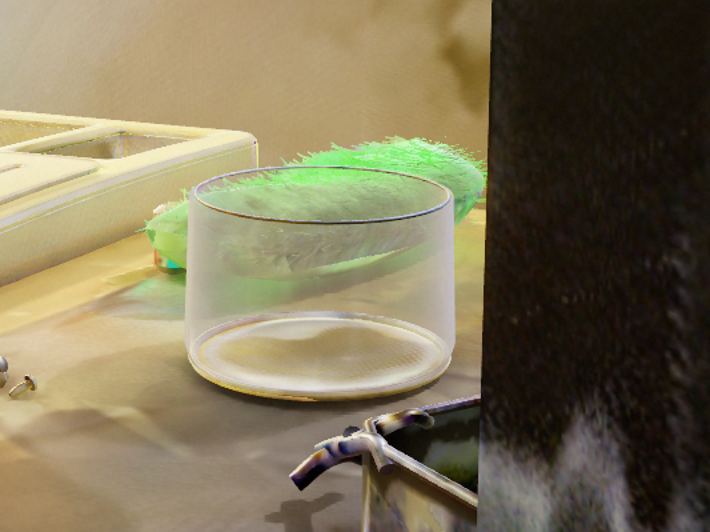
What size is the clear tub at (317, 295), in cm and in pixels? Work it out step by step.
True size ≈ 10.7 cm
Edges: (186, 283), (453, 283)
Apparent size = 453 − 186 = 267 px
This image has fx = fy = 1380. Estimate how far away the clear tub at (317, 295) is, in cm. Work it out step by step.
Depth = focal length × true size / apparent size = 1380 × 10.7 / 267 = 55.3 cm
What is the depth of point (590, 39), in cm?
29.5
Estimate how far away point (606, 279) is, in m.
0.300
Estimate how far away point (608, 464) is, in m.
0.308
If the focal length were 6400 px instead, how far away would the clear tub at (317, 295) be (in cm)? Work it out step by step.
Depth = focal length × true size / apparent size = 6400 × 10.7 / 267 = 256.5 cm
